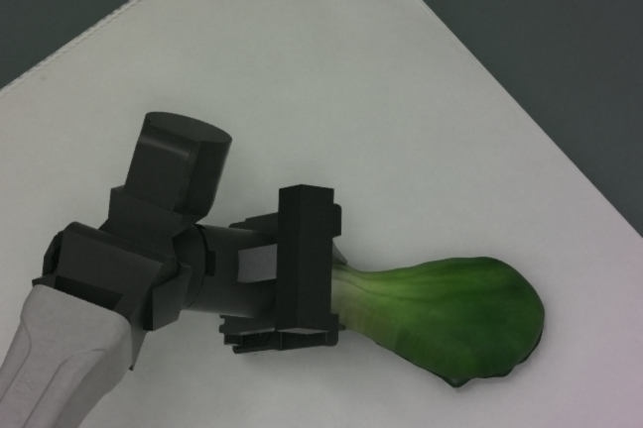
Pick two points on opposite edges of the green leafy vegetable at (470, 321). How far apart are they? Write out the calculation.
Physical span ~ 13.5 cm
Edge pixels: (347, 329), (544, 317)
Apparent span = sqrt((544 - 347)**2 + (329 - 317)**2) = 197 px
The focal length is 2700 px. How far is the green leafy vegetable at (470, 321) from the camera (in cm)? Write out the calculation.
Depth = focal length * physical span / apparent span = 2700 * 13.5 / 197 = 185.0 cm
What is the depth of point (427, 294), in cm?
183.2
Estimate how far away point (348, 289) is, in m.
1.847
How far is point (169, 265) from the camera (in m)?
1.650
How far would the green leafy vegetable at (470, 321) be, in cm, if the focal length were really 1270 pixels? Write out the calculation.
Depth = focal length * physical span / apparent span = 1270 * 13.5 / 197 = 87.0 cm
